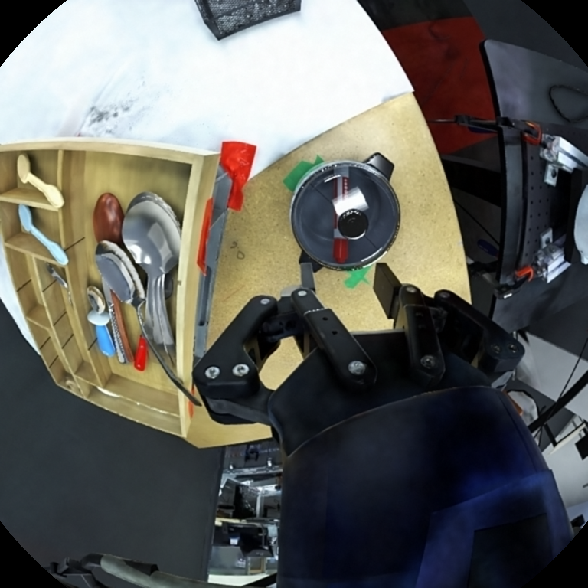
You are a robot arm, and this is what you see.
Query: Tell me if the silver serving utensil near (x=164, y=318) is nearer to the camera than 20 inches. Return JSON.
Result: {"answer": true}
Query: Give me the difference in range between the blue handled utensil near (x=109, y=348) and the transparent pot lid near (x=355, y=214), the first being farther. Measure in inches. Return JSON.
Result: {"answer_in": 2.0}
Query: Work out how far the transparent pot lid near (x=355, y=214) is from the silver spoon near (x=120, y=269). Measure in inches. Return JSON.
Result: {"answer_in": 9.8}
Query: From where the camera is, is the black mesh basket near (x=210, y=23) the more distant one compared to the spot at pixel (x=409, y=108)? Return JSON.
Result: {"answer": false}
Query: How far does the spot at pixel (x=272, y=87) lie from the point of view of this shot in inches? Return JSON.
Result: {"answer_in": 9.3}
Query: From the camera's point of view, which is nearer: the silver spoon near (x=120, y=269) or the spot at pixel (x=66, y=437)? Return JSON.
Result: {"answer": "silver spoon near (x=120, y=269)"}
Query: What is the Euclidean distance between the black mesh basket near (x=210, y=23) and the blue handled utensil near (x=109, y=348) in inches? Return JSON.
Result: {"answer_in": 16.6}
